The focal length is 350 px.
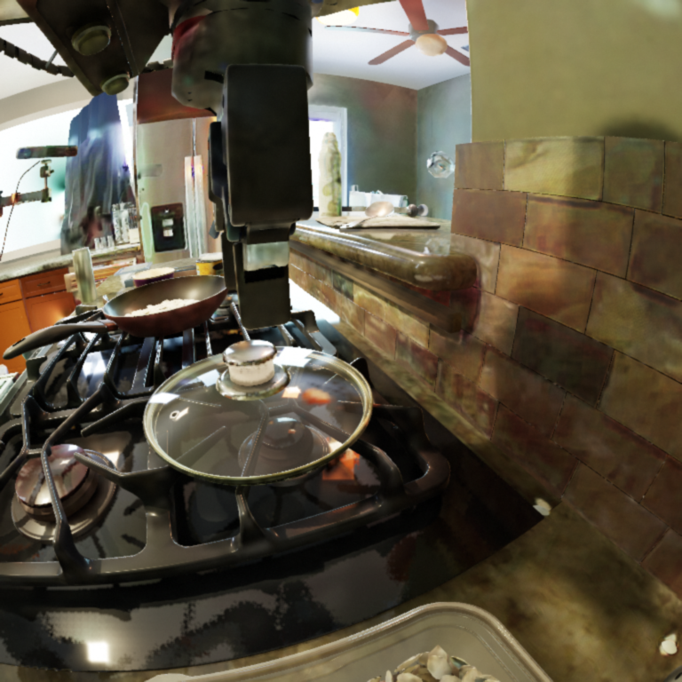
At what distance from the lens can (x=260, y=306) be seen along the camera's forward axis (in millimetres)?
143

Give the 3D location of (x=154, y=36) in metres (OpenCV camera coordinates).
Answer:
(-0.103, -0.167, 0.121)

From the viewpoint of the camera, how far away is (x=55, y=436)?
22.9 cm

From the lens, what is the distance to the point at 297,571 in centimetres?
20.0

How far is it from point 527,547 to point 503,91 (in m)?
0.388

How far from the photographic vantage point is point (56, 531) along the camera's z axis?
14.4cm

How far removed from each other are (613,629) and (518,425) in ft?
0.663

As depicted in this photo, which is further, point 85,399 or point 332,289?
point 332,289

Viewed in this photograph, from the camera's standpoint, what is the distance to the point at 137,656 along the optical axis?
0.123 metres

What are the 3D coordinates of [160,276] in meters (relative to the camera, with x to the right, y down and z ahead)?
(-0.437, -0.156, 0.761)

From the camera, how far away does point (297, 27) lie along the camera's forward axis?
0.117 metres

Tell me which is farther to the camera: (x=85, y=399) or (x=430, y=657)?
(x=85, y=399)

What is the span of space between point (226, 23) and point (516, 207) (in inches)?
10.03

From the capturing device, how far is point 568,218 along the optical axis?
0.696ft

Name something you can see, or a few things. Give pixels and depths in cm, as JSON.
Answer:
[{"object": "tall can", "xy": [86, 269], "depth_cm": 77.8}, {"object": "grate", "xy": [167, 551], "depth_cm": 17.9}, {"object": "clear glass lid", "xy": [264, 410], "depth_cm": 23.7}, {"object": "frying pan", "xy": [208, 290], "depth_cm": 55.1}]

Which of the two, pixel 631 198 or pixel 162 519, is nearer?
pixel 631 198

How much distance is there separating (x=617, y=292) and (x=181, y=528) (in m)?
0.362

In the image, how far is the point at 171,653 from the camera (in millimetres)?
132
